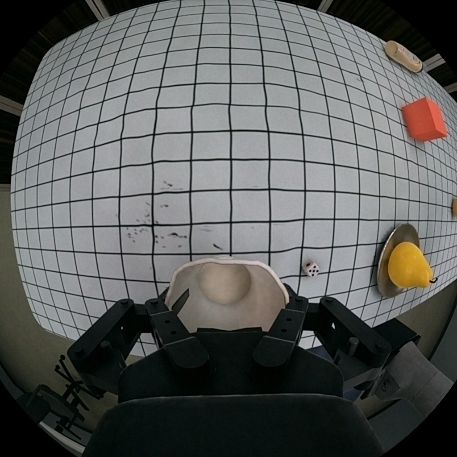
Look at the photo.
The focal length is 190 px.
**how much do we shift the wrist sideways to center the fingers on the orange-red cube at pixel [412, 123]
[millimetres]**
350 mm to the right, approximately.

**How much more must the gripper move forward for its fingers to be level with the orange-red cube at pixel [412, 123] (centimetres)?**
Something like 7.2 cm.

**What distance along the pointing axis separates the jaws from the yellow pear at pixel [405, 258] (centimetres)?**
About 4.8 cm along the axis.

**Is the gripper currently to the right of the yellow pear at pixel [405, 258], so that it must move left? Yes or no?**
No

